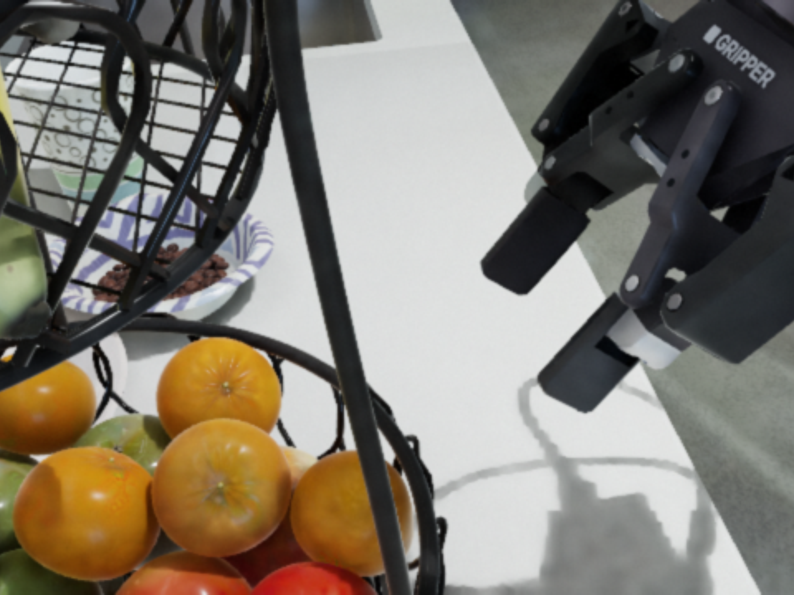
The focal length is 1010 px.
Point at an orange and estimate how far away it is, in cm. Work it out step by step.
Pixel: (222, 466)
Opposite edges: (152, 487), (292, 487)
Span in the image = 292 − 152 = 140 px
Real span ≈ 5.4 cm
Depth = focal length × real span ÷ span in the image = 1010 × 5.4 ÷ 140 = 39.0 cm
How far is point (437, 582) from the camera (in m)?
0.349
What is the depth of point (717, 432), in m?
1.791
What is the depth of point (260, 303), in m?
0.675
